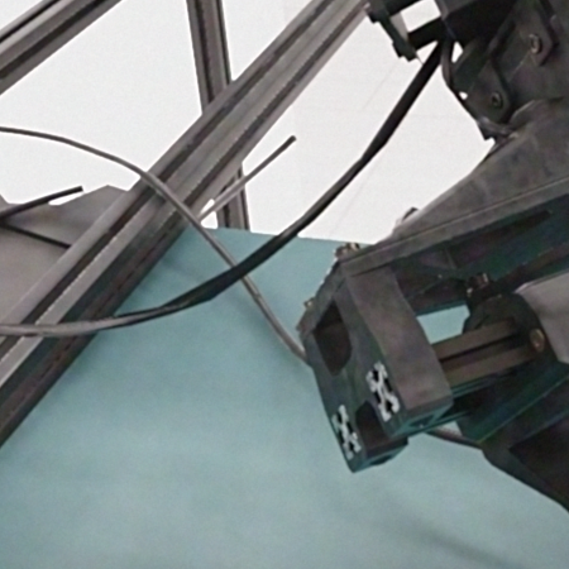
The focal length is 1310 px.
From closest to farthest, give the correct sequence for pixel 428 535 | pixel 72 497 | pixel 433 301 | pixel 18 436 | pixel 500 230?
pixel 500 230 → pixel 433 301 → pixel 428 535 → pixel 72 497 → pixel 18 436

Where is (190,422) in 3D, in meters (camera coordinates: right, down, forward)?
(-0.029, 0.043, 0.404)

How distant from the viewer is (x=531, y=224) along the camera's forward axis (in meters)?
0.275

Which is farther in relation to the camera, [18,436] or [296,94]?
[296,94]

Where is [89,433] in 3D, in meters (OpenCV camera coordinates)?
(-0.060, 0.046, 0.405)

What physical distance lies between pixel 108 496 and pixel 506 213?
6.65 inches

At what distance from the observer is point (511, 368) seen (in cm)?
25.8

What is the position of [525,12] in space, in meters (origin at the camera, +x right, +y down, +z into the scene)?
(0.052, -0.058, 0.279)

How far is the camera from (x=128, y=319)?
323mm

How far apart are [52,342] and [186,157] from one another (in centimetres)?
13.5

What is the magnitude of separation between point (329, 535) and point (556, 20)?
15.5cm

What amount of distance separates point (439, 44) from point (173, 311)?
0.298 ft

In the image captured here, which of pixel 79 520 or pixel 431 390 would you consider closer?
pixel 431 390

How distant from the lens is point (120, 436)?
402mm

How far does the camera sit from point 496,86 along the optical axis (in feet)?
0.982

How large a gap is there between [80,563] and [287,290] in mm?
144

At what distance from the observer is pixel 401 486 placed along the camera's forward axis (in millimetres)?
369

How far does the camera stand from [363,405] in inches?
10.62

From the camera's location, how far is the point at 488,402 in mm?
283

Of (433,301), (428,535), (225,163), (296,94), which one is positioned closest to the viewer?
(433,301)

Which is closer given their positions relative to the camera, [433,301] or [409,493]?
[433,301]

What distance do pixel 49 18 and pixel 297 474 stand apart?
380 mm

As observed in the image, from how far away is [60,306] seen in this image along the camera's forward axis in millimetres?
435
